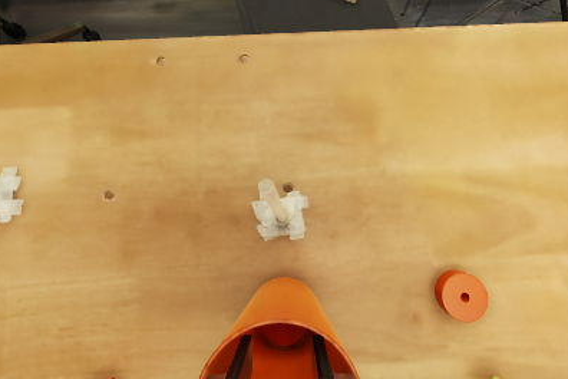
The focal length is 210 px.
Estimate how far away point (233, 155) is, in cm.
19.4
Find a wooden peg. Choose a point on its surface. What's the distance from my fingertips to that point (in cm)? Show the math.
Where the fingertips would meet: pixel (282, 350), depth ≈ 12.8 cm
Wooden peg: pixel (290, 216), depth ≈ 18.3 cm
Ahead = object depth − fingertip depth = 18.3 − 12.8 = 5.5 cm
Right of the fingertips ≈ 0.5 cm
Down from the fingertips ≈ -7.0 cm
Total distance = √(ahead² + right² + down²) = √(5.5² + 0.5² + (-7.0)²) = 8.9 cm
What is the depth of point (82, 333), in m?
0.174
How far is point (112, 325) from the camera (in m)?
0.175
